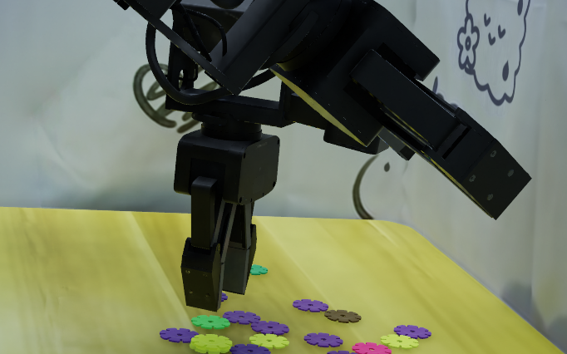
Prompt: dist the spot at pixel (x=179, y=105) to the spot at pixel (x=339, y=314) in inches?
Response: 10.6

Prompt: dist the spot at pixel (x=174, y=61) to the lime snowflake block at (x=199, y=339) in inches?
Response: 8.8

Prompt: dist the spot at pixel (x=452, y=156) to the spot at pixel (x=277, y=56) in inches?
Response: 3.7

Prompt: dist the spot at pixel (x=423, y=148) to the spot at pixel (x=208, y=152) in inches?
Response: 16.6

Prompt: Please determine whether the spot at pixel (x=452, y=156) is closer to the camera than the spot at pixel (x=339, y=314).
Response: yes

